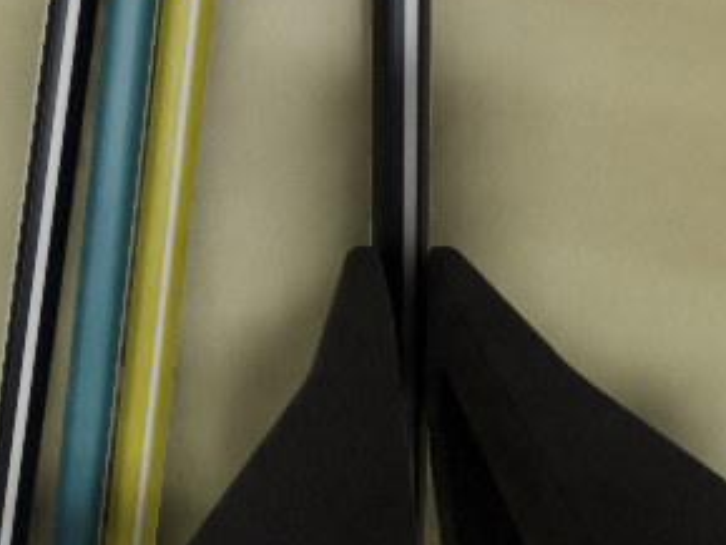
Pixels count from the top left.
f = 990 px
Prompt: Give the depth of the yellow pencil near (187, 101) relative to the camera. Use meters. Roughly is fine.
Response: Somewhere near 0.13 m.

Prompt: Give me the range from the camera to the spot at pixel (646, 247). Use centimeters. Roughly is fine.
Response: 15 cm or so.

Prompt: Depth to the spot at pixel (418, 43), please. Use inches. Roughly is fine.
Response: Depth: 5 in.

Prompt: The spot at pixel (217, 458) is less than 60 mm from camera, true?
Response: No

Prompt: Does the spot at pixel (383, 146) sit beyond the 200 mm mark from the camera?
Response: No

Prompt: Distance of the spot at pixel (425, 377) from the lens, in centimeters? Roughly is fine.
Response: The camera is 12 cm from the spot at pixel (425, 377).

